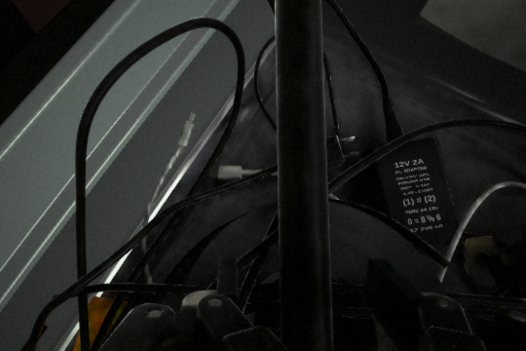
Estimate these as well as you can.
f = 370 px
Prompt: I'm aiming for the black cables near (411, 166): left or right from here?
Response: right

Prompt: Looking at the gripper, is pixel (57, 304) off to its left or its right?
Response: left

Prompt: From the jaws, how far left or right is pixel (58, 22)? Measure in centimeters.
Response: left by 20.9 centimeters

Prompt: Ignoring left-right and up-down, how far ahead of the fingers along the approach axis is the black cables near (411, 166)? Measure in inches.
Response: 4.5 inches

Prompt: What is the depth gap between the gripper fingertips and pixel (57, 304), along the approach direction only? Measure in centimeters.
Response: 3.6 centimeters

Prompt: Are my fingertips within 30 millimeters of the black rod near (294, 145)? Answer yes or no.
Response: no

